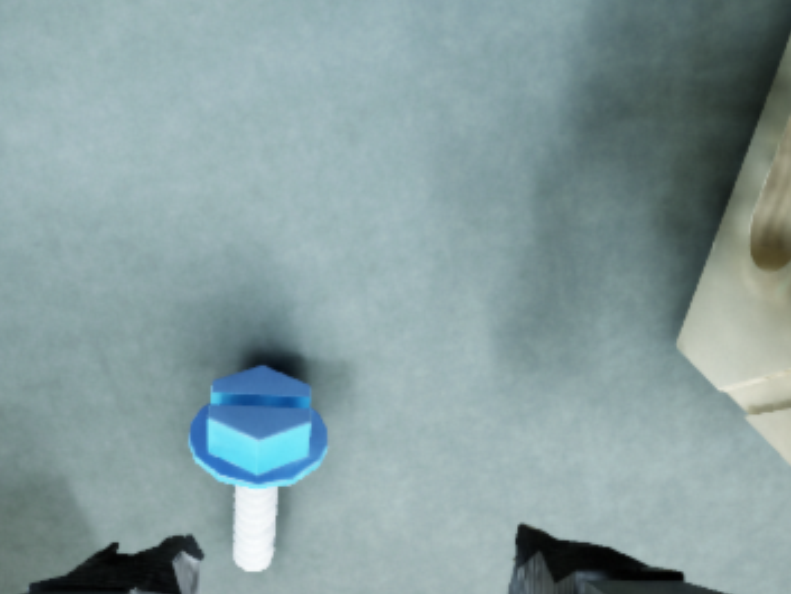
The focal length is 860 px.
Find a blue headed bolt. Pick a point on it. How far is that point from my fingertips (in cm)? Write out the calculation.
Where the fingertips would meet: at (358, 552), depth ≈ 13.2 cm
Blue headed bolt: at (263, 449), depth ≈ 19.6 cm
Ahead = object depth − fingertip depth = 19.6 − 13.2 = 6.4 cm
Right of the fingertips ≈ -2.0 cm
Down from the fingertips ≈ -1.0 cm
Distance = √(ahead² + right² + down²) = √(6.4² + (-2.0)² + (-1.0)²) = 6.8 cm
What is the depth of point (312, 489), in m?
0.238
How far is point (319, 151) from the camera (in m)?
0.200
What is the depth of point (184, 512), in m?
0.240
